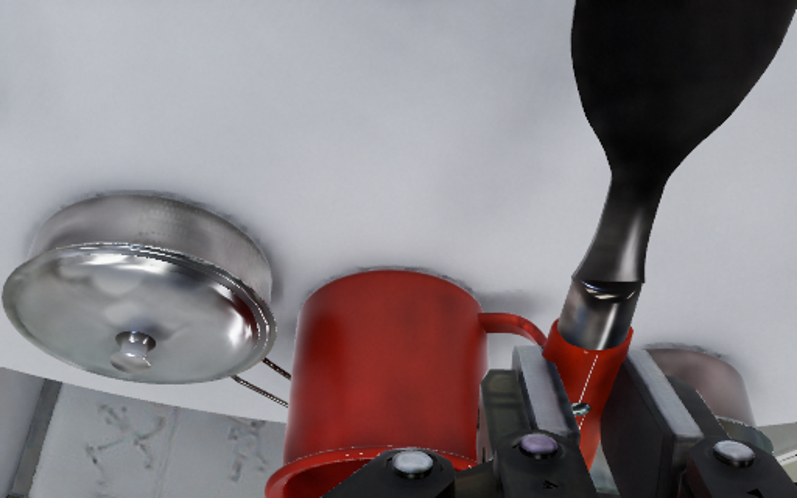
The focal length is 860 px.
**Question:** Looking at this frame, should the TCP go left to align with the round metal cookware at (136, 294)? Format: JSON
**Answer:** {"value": true}

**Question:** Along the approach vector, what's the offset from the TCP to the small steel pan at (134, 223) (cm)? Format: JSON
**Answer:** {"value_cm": 12.7}

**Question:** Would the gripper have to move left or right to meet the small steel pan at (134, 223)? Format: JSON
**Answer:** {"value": "left"}

